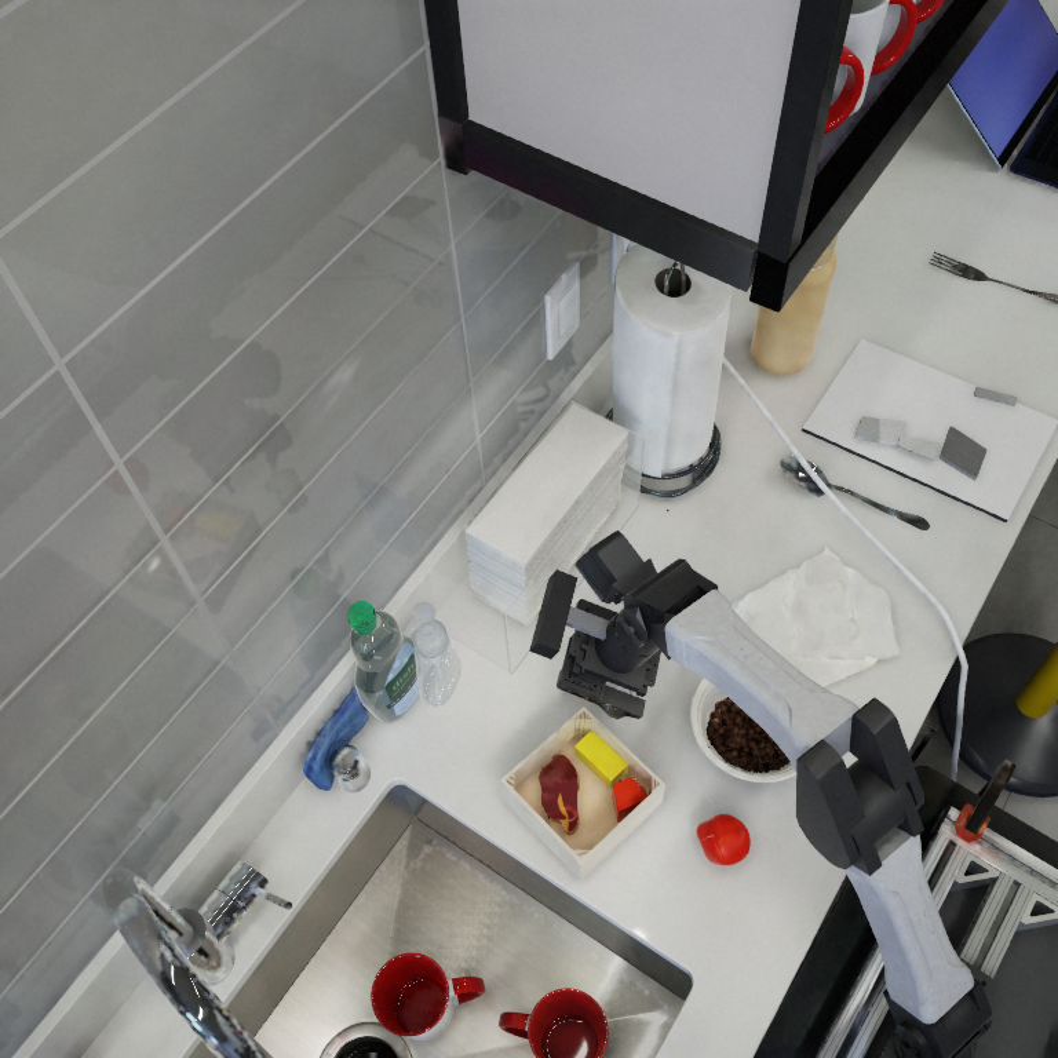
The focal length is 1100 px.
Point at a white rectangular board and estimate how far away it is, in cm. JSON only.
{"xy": [998, 448], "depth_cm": 153.3}
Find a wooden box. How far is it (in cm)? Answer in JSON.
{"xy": [604, 832], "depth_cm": 126.2}
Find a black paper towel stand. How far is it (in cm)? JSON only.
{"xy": [712, 451], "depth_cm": 151.3}
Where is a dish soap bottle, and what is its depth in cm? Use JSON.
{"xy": [382, 693], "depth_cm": 126.6}
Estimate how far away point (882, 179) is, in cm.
184.8
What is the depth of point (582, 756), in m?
1.293
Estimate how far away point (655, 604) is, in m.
1.025
